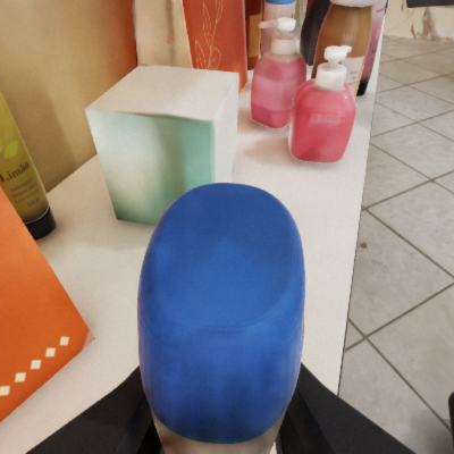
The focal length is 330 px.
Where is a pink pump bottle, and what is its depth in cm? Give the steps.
Location: (313, 120)
Edges: (315, 162), (331, 68)
Apparent size = √((331 - 315)² + (162 - 68)²) = 95 px
Actual size ≈ 9.2 cm
Depth = focal length · actual size / apparent size = 330 · 9.2 / 95 = 32.0 cm
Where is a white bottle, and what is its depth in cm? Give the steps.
Location: (220, 280)
Edges: (137, 318), (303, 318)
Apparent size = 303 - 137 = 166 px
Actual size ≈ 2.9 cm
Depth = focal length · actual size / apparent size = 330 · 2.9 / 166 = 5.8 cm
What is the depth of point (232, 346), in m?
0.051
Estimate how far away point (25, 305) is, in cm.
17.3
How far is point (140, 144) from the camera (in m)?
0.238
